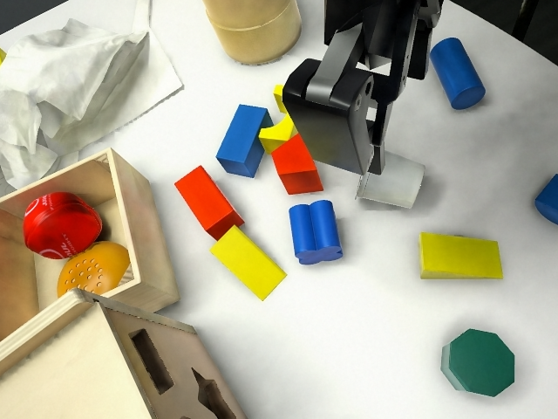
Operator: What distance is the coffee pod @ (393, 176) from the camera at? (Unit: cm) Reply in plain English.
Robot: Seen from the camera, the coffee pod @ (393, 176) lies at a depth of 30.3 cm.
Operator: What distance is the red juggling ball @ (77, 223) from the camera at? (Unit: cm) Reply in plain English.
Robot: Seen from the camera, the red juggling ball @ (77, 223) lies at a depth of 35.0 cm.
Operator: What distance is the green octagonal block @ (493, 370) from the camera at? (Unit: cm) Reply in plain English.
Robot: Seen from the camera, the green octagonal block @ (493, 370) lies at a depth of 23.7 cm.
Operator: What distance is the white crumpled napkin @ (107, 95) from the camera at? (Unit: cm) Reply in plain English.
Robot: Seen from the camera, the white crumpled napkin @ (107, 95) lies at a depth of 46.7 cm.
